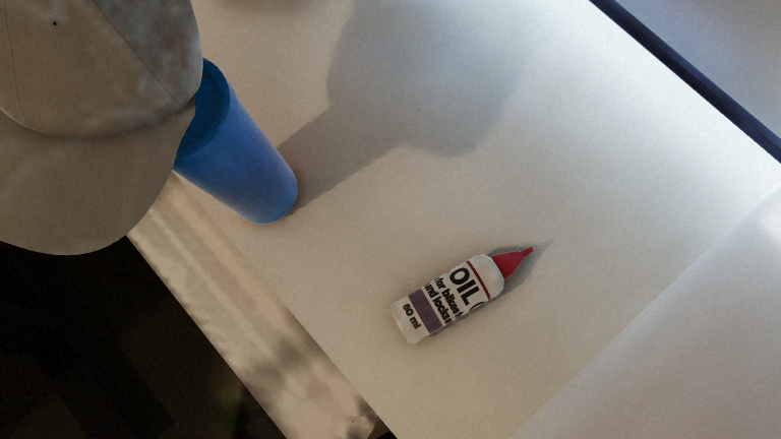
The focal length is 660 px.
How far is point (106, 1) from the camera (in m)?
0.367
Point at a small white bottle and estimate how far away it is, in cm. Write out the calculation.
Location: (430, 300)
Edge pixels: (398, 326), (532, 248)
Size in the image = sqrt((532 - 398)**2 + (326 - 248)**2) = 155 px
Real size ~ 14.2 cm
Distance from the camera = focal length * real size / size in the image = 660 * 14.2 / 155 = 60.5 cm
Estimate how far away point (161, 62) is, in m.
0.389
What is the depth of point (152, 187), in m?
0.422
